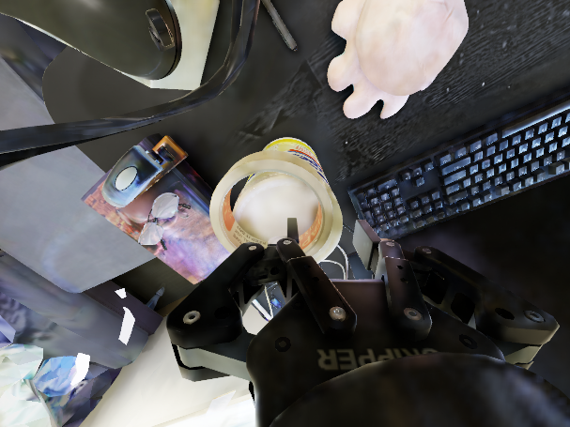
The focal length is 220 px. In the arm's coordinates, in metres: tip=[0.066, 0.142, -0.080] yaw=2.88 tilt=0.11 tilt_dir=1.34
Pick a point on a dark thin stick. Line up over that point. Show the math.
Dark thin stick: pixel (287, 34)
Going straight down, the gripper lands at: (324, 226)
Gap right in the picture ~ -0.032 m
Gap up in the picture ~ 0.159 m
Picture right, in the arm's axes = (cos(yaw), sin(yaw)) = (cos(2.88), sin(2.88)) = (-0.966, 0.259)
Picture up, in the arm's axes = (-sin(yaw), cos(yaw)) = (-0.259, -0.966)
Move = gap right * picture right + gap up * picture up = -0.032 * (-0.966, 0.259) + 0.159 * (-0.259, -0.966) = (-0.010, -0.162) m
New position = tip + move = (0.066, 0.142) + (-0.010, -0.162) = (0.056, -0.020) m
Length of the move = sqrt((-0.010)**2 + (-0.162)**2) = 0.162 m
Lined up already (within 0.02 m)? 0.162 >= 0.02, so no
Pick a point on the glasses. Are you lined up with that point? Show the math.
Glasses: pixel (167, 209)
Going straight down, the gripper lands at: (324, 226)
Gap right in the picture ~ -0.220 m
Gap up in the picture ~ -0.076 m (measured parallel to the ground, though from here the point appears above the landing spot)
Picture right, in the arm's axes = (cos(yaw), sin(yaw)) = (cos(2.88), sin(2.88)) = (-0.966, 0.259)
Picture up, in the arm's axes = (-sin(yaw), cos(yaw)) = (-0.259, -0.966)
Move = gap right * picture right + gap up * picture up = -0.220 * (-0.966, 0.259) + (-0.076) * (-0.259, -0.966) = (0.232, 0.016) m
New position = tip + move = (0.066, 0.142) + (0.232, 0.016) = (0.298, 0.158) m
Length of the move = sqrt(0.232**2 + 0.016**2) = 0.233 m
Lined up (within 0.02 m)? 0.233 >= 0.02, so no
